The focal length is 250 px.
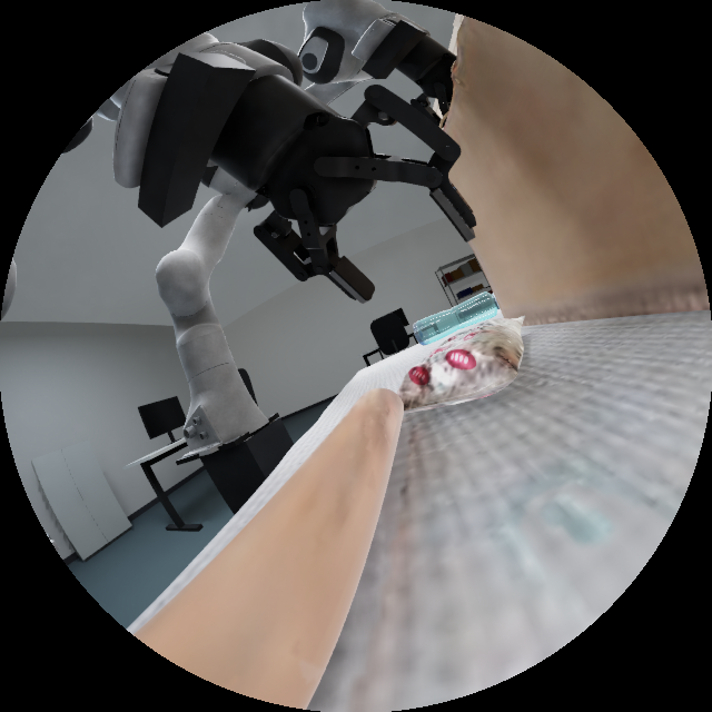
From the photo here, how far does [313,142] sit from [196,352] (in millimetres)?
419

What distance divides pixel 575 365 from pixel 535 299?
14.2cm

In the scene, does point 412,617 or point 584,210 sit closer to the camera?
point 412,617

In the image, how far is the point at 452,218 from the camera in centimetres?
11.7

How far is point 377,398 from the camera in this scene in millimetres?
128

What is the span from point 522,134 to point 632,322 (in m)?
0.15

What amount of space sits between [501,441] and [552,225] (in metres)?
0.18

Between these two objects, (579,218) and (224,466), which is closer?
(579,218)

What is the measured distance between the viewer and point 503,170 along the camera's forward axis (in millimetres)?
150

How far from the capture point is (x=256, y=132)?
0.08 metres

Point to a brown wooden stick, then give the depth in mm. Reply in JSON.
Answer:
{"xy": [298, 579], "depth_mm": 28}

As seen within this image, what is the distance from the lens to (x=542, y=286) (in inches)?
7.12

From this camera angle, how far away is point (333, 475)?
5.9cm

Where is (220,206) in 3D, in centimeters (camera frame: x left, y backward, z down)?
(33.1, -46.2, -36.6)

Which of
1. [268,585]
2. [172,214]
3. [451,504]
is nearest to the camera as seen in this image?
[268,585]

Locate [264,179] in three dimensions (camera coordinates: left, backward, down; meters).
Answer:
(0.055, -0.114, -0.106)

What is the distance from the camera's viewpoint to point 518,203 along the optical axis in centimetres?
15.6

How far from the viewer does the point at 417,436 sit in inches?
4.79
